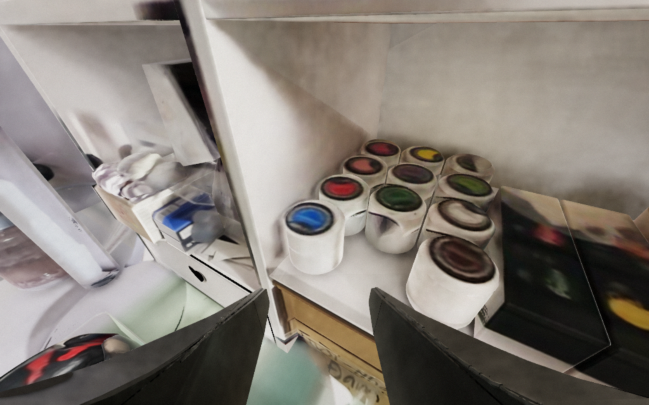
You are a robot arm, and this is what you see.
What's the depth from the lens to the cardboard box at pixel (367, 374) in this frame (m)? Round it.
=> It's 0.19 metres away.
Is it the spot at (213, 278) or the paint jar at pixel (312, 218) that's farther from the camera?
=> The spot at (213, 278).
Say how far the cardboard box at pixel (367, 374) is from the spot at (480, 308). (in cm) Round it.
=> My estimate is 13 centimetres.
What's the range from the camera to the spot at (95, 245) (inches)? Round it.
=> 10 inches, roughly.
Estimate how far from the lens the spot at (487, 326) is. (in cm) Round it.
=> 11 centimetres.
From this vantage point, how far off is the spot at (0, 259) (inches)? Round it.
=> Looks like 10 inches.
